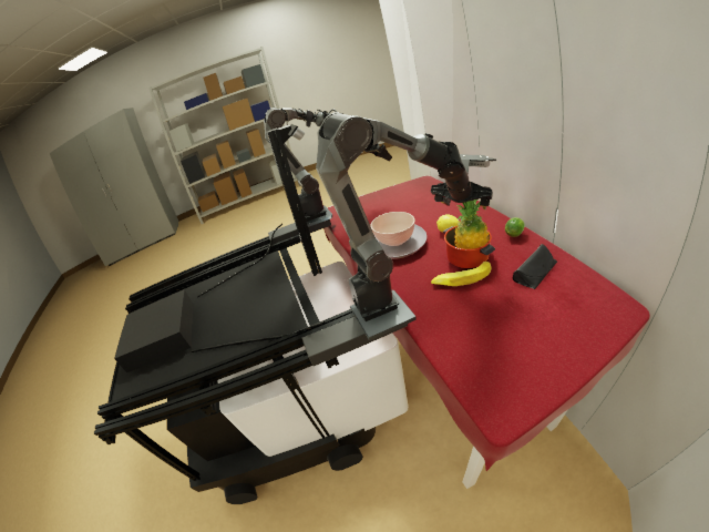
[request] The pink bowl at (400,222) and the red pot at (482,254): which of them is farther from the lens? Reply in plain English.
[reply] The pink bowl sits farther back.
[request] What's the depth to the yellow banana at (475,276)? (in inches) Reply in plain English.
[reply] It's 32.7 in away.
[request] which of point (234,446) and the black case at (545,261) does the camera see from farther away
Reply in plain English.
[reply] It's point (234,446).
